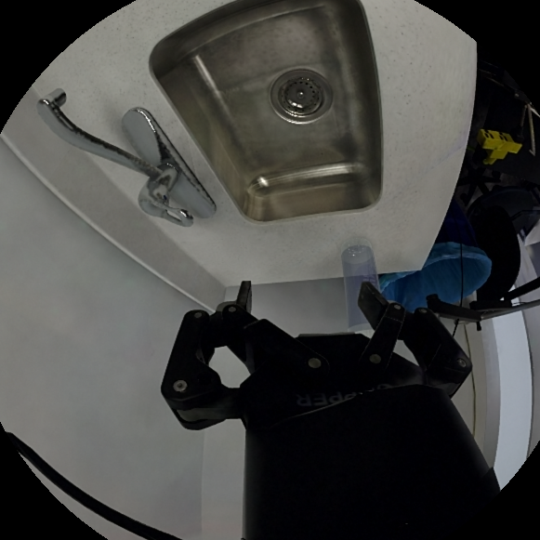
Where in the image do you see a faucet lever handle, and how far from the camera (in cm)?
[160,195], 24.4 cm

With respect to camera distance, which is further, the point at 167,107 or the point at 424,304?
the point at 424,304

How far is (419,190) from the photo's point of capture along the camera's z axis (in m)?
0.294

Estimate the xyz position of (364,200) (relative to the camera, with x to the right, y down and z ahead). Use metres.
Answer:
(0.190, -0.142, 0.388)

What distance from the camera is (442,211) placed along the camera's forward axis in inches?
12.49

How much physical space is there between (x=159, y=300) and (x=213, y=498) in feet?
2.111

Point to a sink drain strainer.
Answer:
(302, 89)

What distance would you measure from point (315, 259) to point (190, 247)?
0.316 metres

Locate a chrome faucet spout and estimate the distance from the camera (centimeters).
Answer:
(134, 163), 21.1 centimeters

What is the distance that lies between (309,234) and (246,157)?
0.226 m

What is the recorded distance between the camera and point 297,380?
0.072 metres

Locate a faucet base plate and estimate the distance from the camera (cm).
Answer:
[148, 142], 24.5 cm

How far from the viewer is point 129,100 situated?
0.625 ft

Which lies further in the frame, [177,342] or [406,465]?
[177,342]

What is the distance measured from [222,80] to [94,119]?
0.236 metres

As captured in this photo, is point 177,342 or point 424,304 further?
point 424,304

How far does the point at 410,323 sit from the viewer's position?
0.356 feet

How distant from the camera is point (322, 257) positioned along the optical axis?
1.683ft

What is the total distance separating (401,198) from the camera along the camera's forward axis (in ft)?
1.045

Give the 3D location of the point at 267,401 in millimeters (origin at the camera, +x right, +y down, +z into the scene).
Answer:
(-1, 45, 64)

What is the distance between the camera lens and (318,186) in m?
0.456
